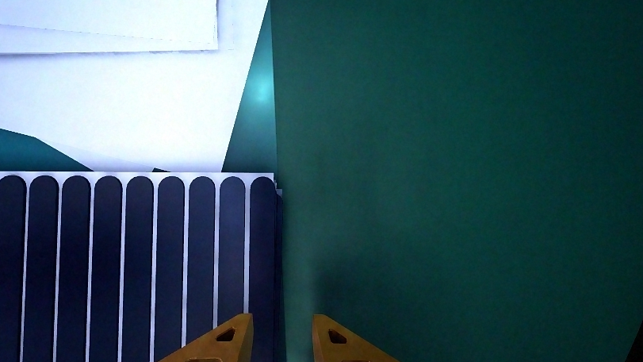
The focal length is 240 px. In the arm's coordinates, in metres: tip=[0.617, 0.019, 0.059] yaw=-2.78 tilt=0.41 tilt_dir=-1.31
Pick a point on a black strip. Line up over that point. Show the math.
Black strip: at (261, 356)
Going straight down, the gripper lands at: (280, 278)
Error right in the picture ≈ -0.010 m
Error up in the picture ≈ -0.034 m
Picture right, in the arm's axes = (cos(yaw), sin(yaw)) = (cos(-2.78), sin(-2.78)) = (-0.935, -0.354)
Picture up, in the arm's axes = (-sin(yaw), cos(yaw)) = (0.354, -0.935)
Move = error right · picture right + error up · picture up = -0.010 · (-0.935, -0.354) + (-0.034) · (0.354, -0.935) = (-0.003, 0.035) m
New position = tip + move = (0.617, 0.019) + (-0.003, 0.035) = (0.614, 0.054) m
Length of the move = √((-0.003)² + 0.035²) = 0.035 m
Lined up to begin with (within 0.02 m)? 0.035 ≥ 0.02, so no
